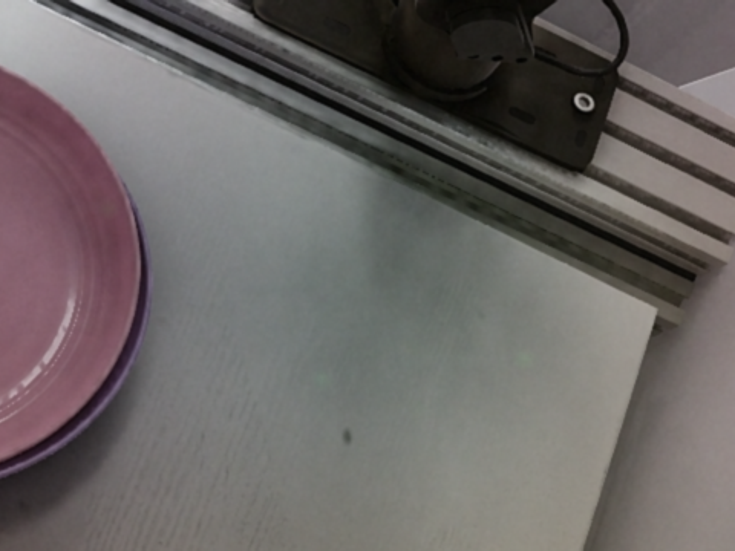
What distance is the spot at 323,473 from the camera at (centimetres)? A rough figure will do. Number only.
72
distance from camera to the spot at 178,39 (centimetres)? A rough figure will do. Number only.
79
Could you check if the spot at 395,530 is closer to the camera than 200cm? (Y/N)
Y.
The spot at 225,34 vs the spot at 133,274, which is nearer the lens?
spot at 133,274
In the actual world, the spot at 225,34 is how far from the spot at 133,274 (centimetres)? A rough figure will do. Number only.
17
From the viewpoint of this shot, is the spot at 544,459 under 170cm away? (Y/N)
Y.
